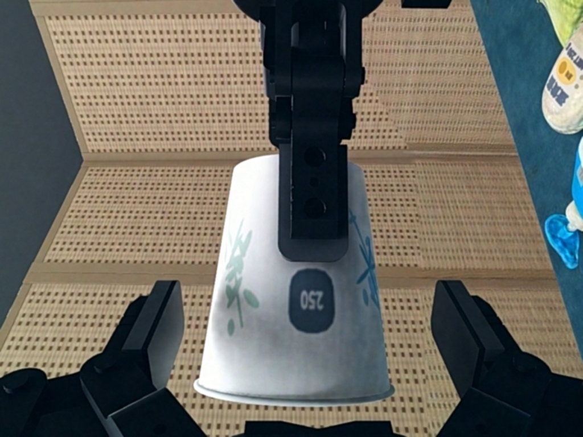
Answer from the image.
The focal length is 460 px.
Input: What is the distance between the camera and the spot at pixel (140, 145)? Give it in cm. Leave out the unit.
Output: 147.7
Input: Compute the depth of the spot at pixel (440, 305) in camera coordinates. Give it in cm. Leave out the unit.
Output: 15.0
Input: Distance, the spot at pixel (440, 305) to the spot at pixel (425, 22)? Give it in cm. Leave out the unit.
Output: 125.4
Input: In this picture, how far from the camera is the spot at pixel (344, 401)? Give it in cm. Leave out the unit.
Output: 13.8
